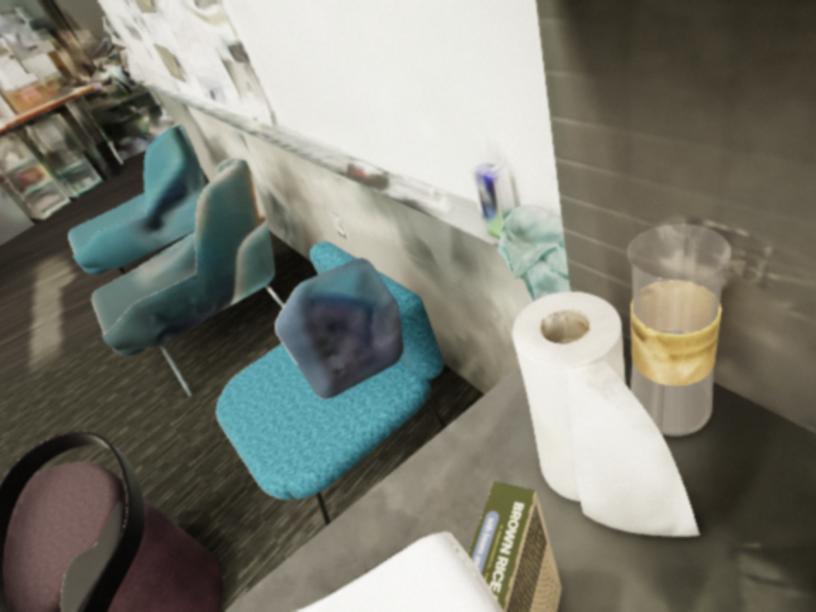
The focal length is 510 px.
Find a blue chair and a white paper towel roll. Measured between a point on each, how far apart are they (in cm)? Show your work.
Blue chair: at (312, 425), depth ≈ 124.2 cm
White paper towel roll: at (573, 350), depth ≈ 40.6 cm
Difference across the image ≈ 52.0 cm
Depth difference = 124.2 - 40.6 = 83.6 cm
Distance = √(difference across the image² + depth difference²) = √(52.0² + 83.6²) = 98.5 cm
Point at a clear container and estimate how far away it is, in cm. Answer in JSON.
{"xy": [680, 261], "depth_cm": 49.5}
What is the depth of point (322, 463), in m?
1.15
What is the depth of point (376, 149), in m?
1.30
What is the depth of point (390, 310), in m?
1.03
